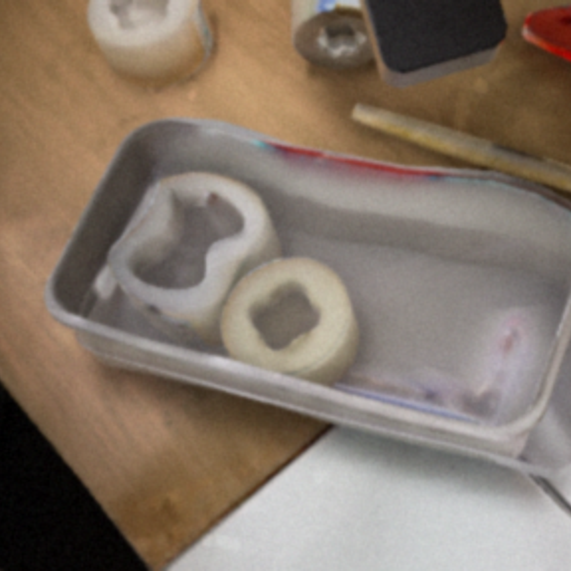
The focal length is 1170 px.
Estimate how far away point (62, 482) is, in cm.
110.5
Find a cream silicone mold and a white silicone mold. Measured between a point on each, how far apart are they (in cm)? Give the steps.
Cream silicone mold: at (326, 340), depth ~ 56.6 cm
White silicone mold: at (123, 266), depth ~ 60.0 cm
Gap across the image ~ 11.1 cm
Depth gap = 60.0 - 56.6 = 3.4 cm
Distance = sqrt(gap across the image**2 + depth gap**2) = sqrt(11.1**2 + 3.4**2) = 11.6 cm
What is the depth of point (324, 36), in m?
0.682
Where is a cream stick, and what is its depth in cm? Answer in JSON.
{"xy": [427, 131], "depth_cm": 65.3}
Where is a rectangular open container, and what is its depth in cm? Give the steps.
Pixel: (502, 334)
Edges: (304, 413), (369, 158)
Span in the image = sqrt((369 - 304)**2 + (413 - 158)**2) = 263 px
True span ~ 13.0 cm
Depth = focal length * true span / span in the image = 1170 * 13.0 / 263 = 57.8 cm
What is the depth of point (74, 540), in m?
1.076
